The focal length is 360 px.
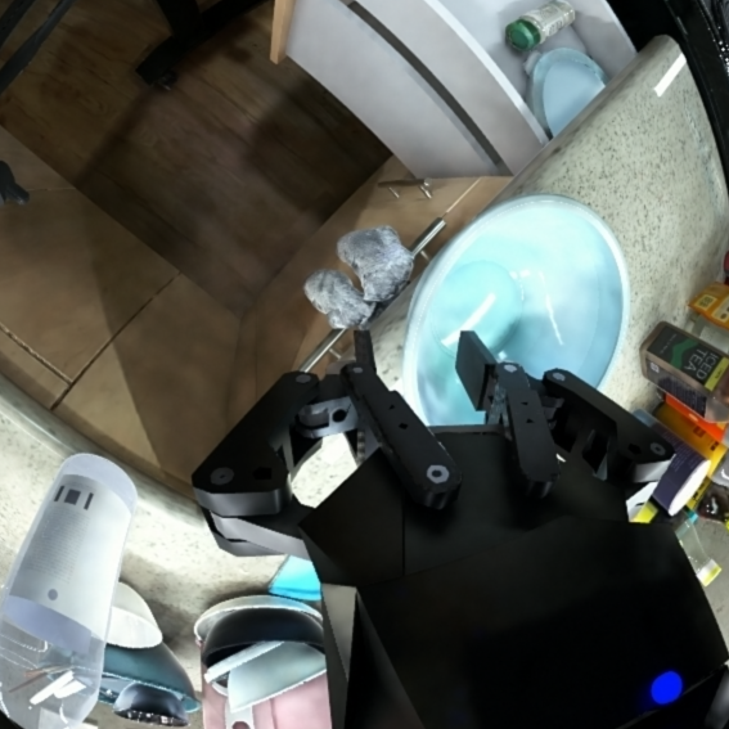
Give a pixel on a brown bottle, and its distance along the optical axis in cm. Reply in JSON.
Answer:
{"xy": [707, 385], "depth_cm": 26.5}

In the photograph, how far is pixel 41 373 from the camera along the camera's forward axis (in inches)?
11.28

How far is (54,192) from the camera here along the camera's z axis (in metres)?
0.565

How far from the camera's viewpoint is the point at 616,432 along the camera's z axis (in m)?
0.091

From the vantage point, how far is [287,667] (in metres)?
0.293

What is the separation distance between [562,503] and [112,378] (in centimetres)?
48.1

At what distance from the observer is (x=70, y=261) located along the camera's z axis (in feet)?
1.527

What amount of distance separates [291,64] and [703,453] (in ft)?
4.129

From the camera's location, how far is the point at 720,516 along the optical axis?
1.002 ft

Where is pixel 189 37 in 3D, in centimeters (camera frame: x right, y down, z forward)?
(-43.4, -83.6, 58.1)

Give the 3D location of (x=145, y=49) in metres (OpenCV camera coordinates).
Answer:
(-0.613, -0.909, 0.623)

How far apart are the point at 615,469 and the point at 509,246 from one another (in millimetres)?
202

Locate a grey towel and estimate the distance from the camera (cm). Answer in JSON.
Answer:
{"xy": [376, 255], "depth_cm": 33.0}

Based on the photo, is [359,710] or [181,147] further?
[181,147]

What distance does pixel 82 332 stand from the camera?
0.390 meters

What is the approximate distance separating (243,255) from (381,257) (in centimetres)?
79.4

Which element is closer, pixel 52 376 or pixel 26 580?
pixel 26 580

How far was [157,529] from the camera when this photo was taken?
0.969 feet

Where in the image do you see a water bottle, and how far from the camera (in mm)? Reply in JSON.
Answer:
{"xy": [54, 598], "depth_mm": 126}

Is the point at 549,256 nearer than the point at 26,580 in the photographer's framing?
No
